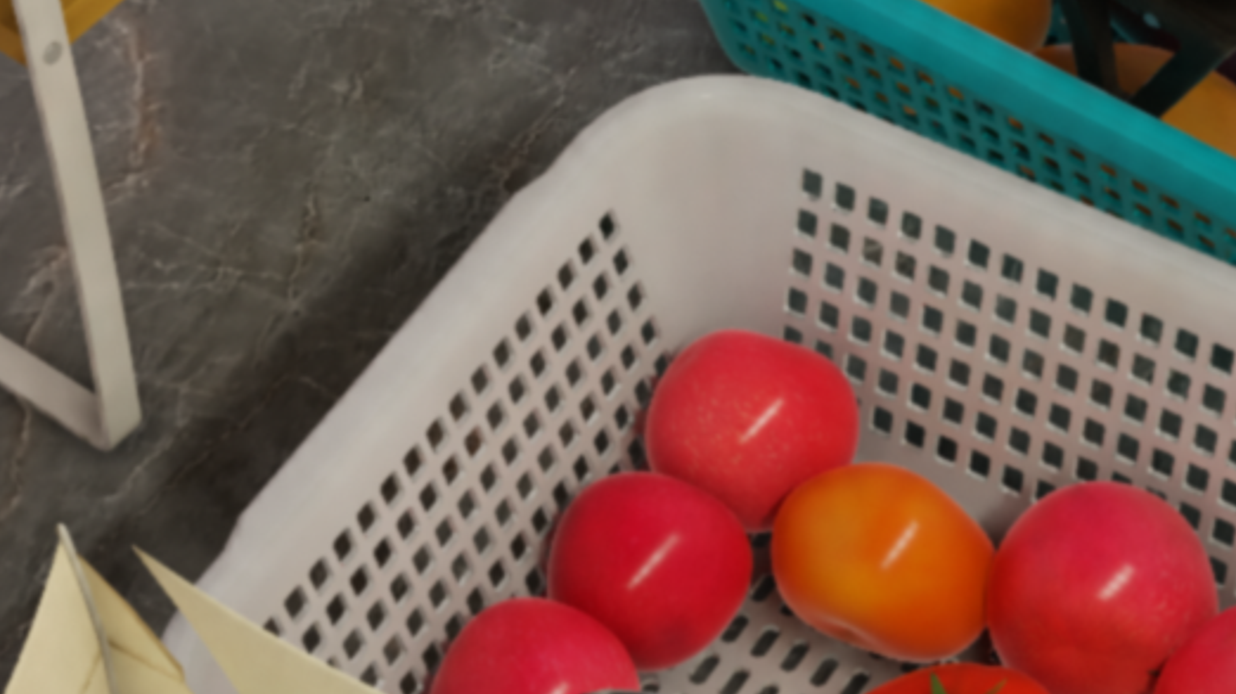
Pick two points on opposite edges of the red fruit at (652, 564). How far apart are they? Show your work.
Actual span ≈ 5.3 cm
Edges: (573, 500), (726, 625)
Span in pixels = √((726 - 573)² + (625 - 500)²) = 198 px
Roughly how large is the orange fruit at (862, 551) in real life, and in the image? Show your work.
Actual span ≈ 6.0 cm
Edges: (774, 522), (987, 592)
Span in pixels = √((987 - 774)² + (592 - 522)²) = 224 px
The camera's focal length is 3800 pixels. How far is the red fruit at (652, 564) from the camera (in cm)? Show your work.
Distance from the camera = focal length × actual span / span in pixels = 3800 × 5.3 / 198 = 101.7 cm
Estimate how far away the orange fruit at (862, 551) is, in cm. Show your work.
Distance from the camera = focal length × actual span / span in pixels = 3800 × 6.0 / 224 = 101.8 cm
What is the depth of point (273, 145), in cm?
118.2
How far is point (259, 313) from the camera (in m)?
1.136
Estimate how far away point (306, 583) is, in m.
0.954
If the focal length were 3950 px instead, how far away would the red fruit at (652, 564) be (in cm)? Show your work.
Distance from the camera = focal length × actual span / span in pixels = 3950 × 5.3 / 198 = 105.7 cm
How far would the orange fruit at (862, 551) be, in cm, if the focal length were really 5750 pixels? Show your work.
Distance from the camera = focal length × actual span / span in pixels = 5750 × 6.0 / 224 = 154.0 cm
